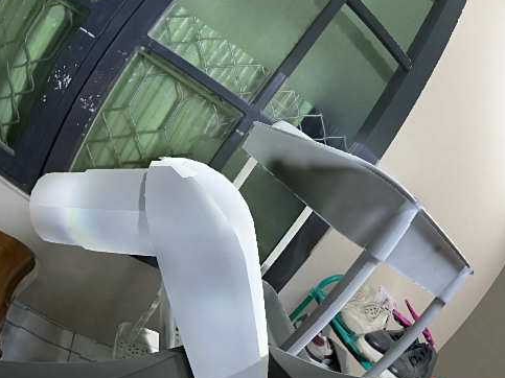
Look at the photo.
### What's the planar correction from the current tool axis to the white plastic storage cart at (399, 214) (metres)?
right 0.117 m / up 0.036 m

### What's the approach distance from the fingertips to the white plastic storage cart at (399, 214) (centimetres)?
11.7 cm

